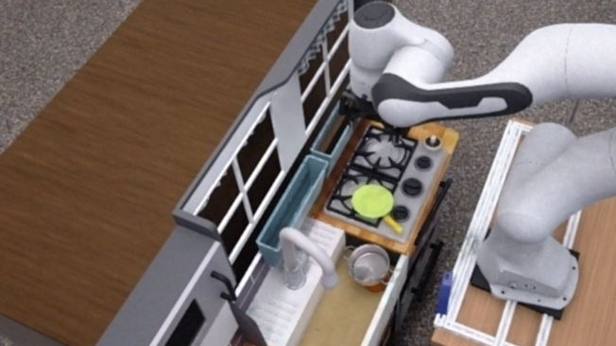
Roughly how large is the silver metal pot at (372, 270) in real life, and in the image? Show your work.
Physical size ~ 9.9 cm
Opposite edges: (347, 266), (389, 263)
Size in pixels = sqrt((389 - 347)**2 + (266 - 263)**2) = 42 px
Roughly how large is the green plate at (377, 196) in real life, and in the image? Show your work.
Physical size ~ 9.6 cm
Opposite edges: (353, 195), (392, 206)
Size in pixels = sqrt((392 - 353)**2 + (206 - 195)**2) = 41 px
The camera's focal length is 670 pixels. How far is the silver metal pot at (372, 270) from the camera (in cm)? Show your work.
Distance from the camera = focal length * physical size / size in pixels = 670 * 9.9 / 42 = 157.9 cm
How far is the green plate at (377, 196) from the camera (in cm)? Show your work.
Distance from the camera = focal length * physical size / size in pixels = 670 * 9.6 / 41 = 156.9 cm
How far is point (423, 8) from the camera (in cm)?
280.6
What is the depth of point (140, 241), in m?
1.326
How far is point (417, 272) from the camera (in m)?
1.920
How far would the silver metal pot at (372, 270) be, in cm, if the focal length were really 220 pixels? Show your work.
Distance from the camera = focal length * physical size / size in pixels = 220 * 9.9 / 42 = 51.9 cm
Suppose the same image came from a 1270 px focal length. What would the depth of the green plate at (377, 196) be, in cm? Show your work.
Distance from the camera = focal length * physical size / size in pixels = 1270 * 9.6 / 41 = 297.4 cm
